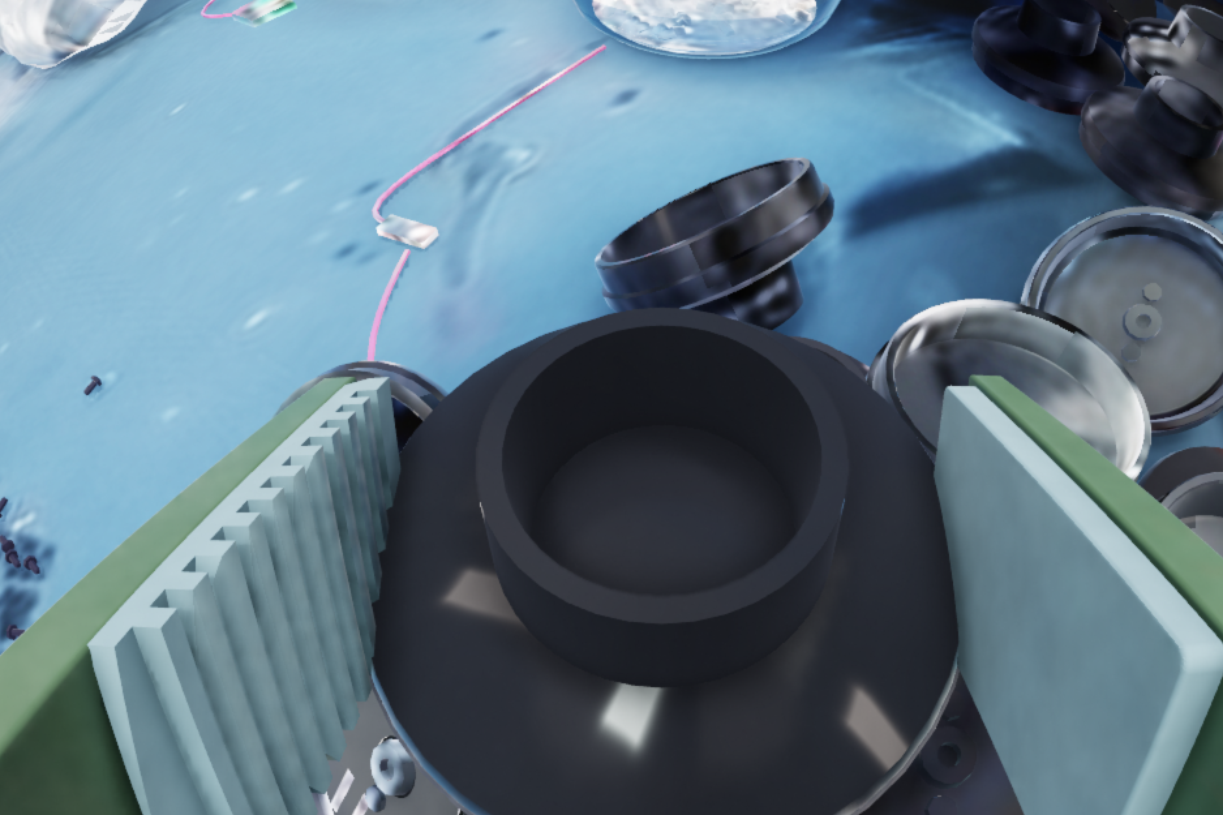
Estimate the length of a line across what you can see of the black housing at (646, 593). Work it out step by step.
Actual size ≈ 5.4 cm
Endpoints: (380, 584), (955, 605)
Size in pixels = √((955 - 380)² + (605 - 584)²) = 575 px
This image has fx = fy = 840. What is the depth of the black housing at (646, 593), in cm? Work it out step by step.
Depth = focal length · actual size / size in pixels = 840 · 5.4 / 575 = 7.9 cm
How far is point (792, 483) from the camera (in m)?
0.08
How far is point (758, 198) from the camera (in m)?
0.20
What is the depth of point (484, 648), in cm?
7.1
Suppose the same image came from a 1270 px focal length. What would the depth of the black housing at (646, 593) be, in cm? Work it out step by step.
Depth = focal length · actual size / size in pixels = 1270 · 5.4 / 575 = 11.9 cm
